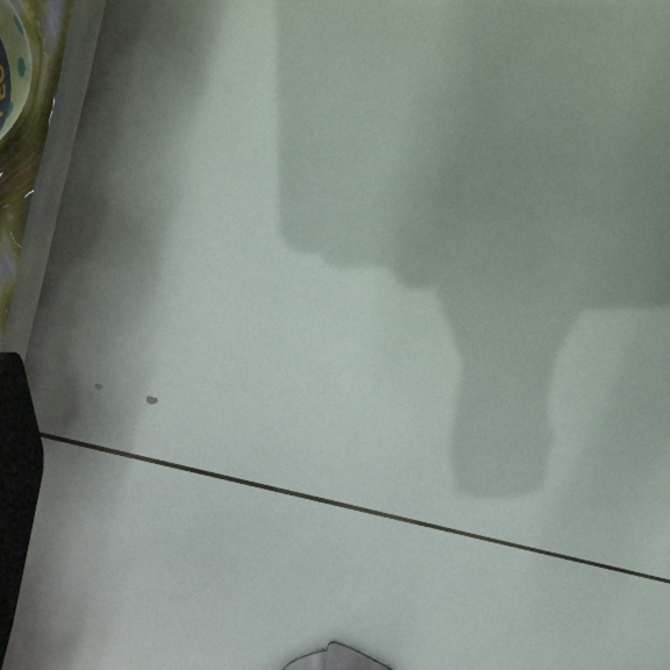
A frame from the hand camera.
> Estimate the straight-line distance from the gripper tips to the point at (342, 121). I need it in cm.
19 centimetres
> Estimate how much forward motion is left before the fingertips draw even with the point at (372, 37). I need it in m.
0.19 metres
